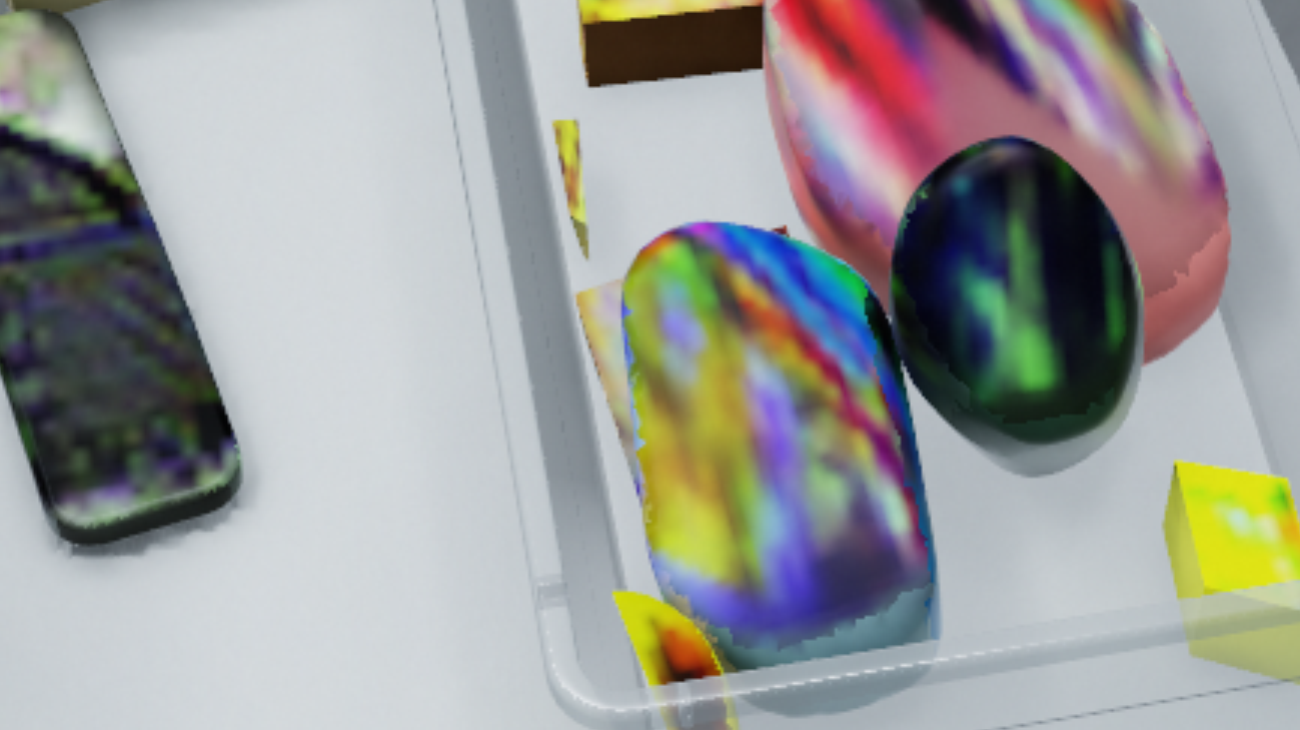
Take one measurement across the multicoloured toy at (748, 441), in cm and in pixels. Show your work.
Physical span ≈ 6.1 cm
Opposite edges: (636, 460), (912, 414)
Span in the image = √((912 - 636)² + (460 - 414)²) = 280 px
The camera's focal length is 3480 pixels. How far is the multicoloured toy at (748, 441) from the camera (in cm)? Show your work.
Depth = focal length · physical span / span in the image = 3480 · 6.1 / 280 = 75.8 cm
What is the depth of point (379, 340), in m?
0.820
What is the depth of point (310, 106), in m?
0.862
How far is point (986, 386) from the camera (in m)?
0.743
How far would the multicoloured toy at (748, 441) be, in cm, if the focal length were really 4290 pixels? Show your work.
Depth = focal length · physical span / span in the image = 4290 · 6.1 / 280 = 93.5 cm
